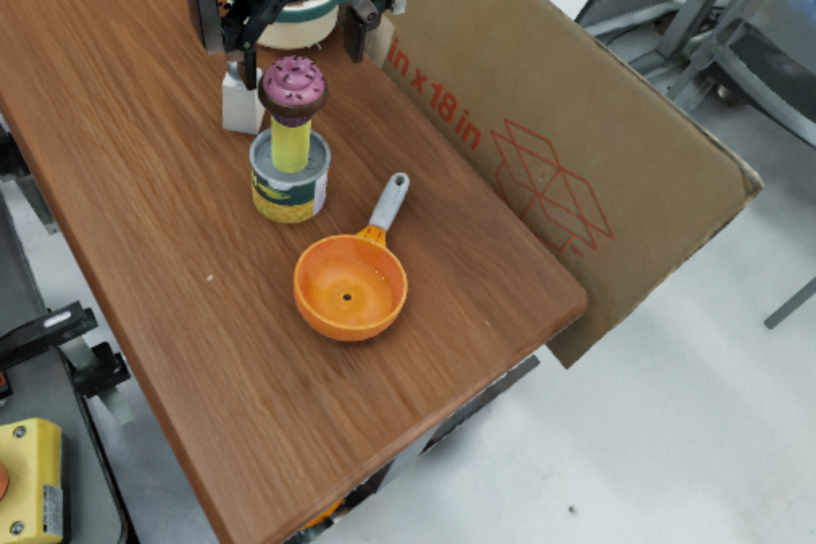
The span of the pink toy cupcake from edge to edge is 0.046 m.
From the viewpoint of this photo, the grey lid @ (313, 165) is 0.522 m away.
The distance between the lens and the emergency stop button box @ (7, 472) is 0.378 m.
